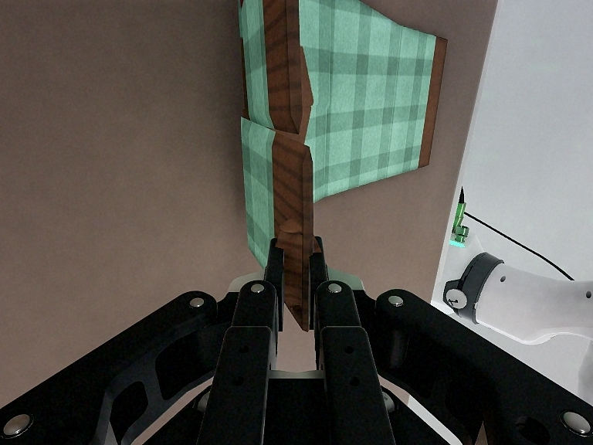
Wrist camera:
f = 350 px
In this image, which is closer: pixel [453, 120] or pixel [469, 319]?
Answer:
pixel [453, 120]
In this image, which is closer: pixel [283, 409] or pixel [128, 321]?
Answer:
pixel [283, 409]
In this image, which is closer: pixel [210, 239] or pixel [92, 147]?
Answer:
pixel [92, 147]
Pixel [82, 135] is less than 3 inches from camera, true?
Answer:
Nope.
